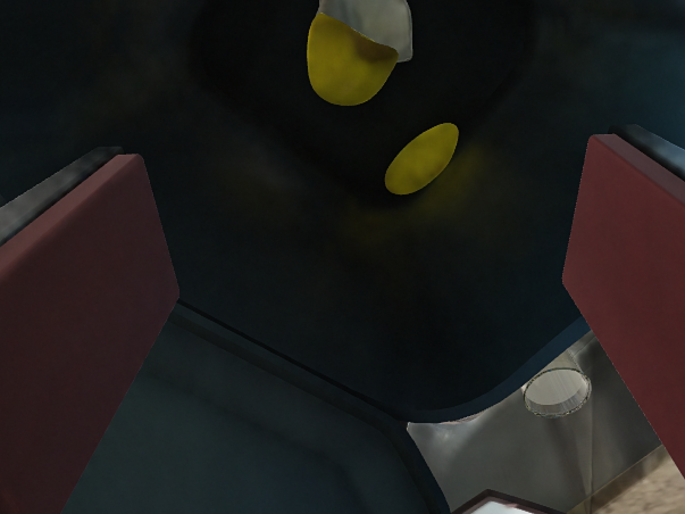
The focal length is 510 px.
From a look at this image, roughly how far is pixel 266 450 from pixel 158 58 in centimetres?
18.4

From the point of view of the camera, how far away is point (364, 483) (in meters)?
0.158

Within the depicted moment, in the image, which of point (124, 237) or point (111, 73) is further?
point (111, 73)

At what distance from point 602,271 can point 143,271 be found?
0.197 ft

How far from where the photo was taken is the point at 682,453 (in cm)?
4.8

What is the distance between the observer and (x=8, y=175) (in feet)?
0.455

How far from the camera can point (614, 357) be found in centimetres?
6.1

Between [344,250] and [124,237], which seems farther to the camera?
[344,250]

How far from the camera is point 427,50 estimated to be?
0.294 m

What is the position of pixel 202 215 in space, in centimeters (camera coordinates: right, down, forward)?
(-5.1, -1.5, 19.1)

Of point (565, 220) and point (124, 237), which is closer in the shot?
point (124, 237)

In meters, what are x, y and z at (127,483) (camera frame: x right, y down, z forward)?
(-0.053, 0.056, 0.127)

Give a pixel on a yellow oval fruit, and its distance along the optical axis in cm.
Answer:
[417,156], 29.5 cm

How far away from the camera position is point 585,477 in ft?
1.753

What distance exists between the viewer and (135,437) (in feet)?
0.438

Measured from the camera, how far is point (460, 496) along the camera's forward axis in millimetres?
611

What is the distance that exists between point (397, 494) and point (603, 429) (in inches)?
18.94

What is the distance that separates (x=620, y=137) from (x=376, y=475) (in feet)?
0.425
